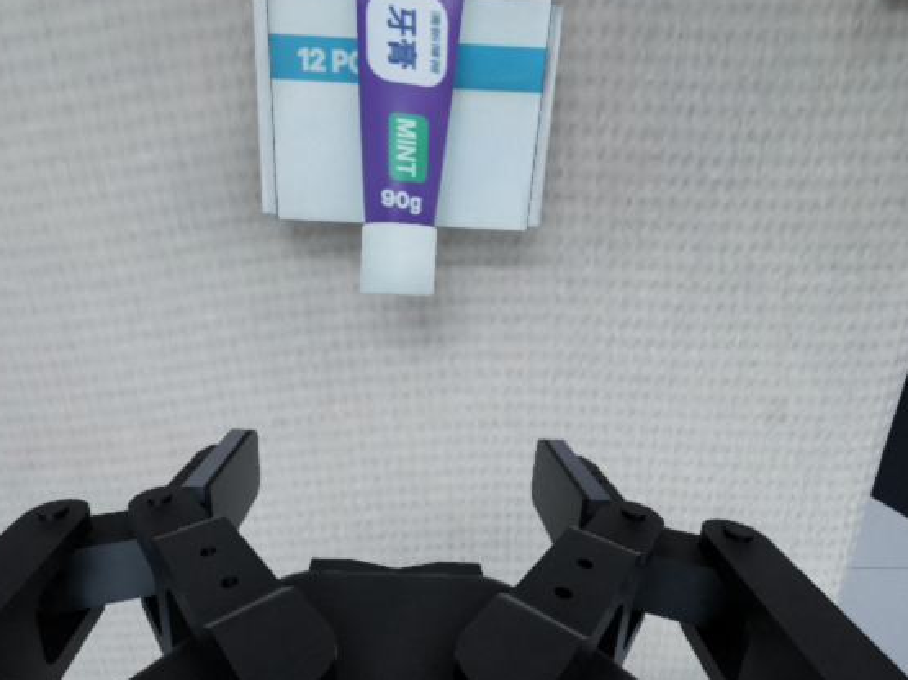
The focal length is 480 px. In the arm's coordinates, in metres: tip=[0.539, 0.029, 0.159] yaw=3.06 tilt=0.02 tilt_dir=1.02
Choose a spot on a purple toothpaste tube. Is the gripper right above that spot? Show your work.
Purple toothpaste tube: pixel (424, 33)
Going straight down, the gripper lands at: (401, 346)
Error right in the image ~ 0.004 m
Error up in the image ~ 0.145 m
Image right, in the arm's axes = (cos(yaw), sin(yaw)) = (cos(3.06), sin(3.06)) = (-0.997, 0.082)
Image up, in the arm's axes = (-sin(yaw), cos(yaw)) = (-0.082, -0.997)
Move = error right * image right + error up * image up = 0.004 * (-0.997, 0.082) + 0.145 * (-0.082, -0.997) = (-0.016, -0.144) m
Goal = tip + move = (0.539, 0.029) + (-0.016, -0.144) = (0.523, -0.115) m
Length of the move = sqrt((-0.016)**2 + (-0.144)**2) = 0.145 m
Lined up (within 0.02 m)? 0.145 >= 0.02, so no
